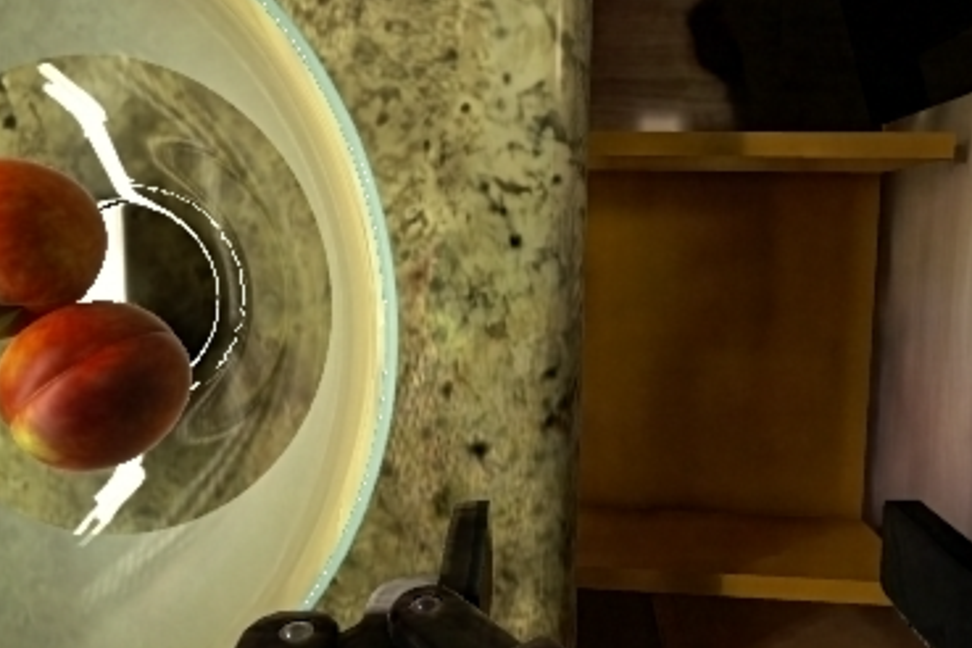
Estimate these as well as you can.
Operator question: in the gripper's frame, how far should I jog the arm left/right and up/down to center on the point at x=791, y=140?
The alignment correction needed for the point at x=791, y=140 in the tool frame is 10.6 centimetres right and 10.9 centimetres up.
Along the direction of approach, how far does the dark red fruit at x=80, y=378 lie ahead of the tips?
The dark red fruit at x=80, y=378 is 8.5 centimetres ahead.
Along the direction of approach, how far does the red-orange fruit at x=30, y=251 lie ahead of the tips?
The red-orange fruit at x=30, y=251 is 9.3 centimetres ahead.
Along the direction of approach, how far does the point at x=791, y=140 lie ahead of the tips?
The point at x=791, y=140 is 21.5 centimetres ahead.
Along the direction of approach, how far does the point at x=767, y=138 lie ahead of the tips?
The point at x=767, y=138 is 21.6 centimetres ahead.
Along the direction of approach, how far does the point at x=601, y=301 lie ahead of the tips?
The point at x=601, y=301 is 30.4 centimetres ahead.
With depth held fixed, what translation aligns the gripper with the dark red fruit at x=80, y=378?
19.8 centimetres left and 1.2 centimetres up should do it.
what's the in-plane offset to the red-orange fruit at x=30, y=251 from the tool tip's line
The offset is 21.9 centimetres left and 5.8 centimetres up.
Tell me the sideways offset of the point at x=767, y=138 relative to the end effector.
For the point at x=767, y=138: 9.4 centimetres right.
